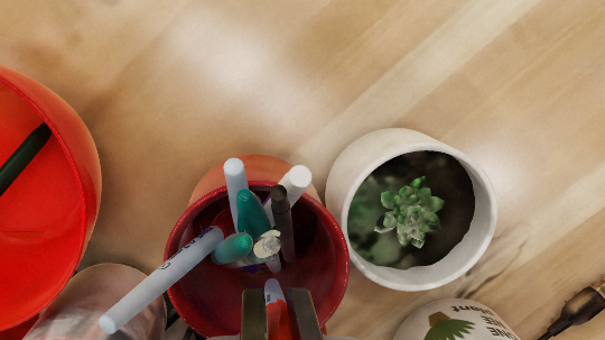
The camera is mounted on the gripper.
Which way is the black usb cable at <592, 297> from the fingertips, left or right, and how far in millimeters?
Right: 213 mm.
up or down in the cam view to aim at the white succulent pot at <398, 186>
Up.
Whether the white succulent pot at <398, 186> is to the gripper's right. Write 1 for yes and 0 for no.
1
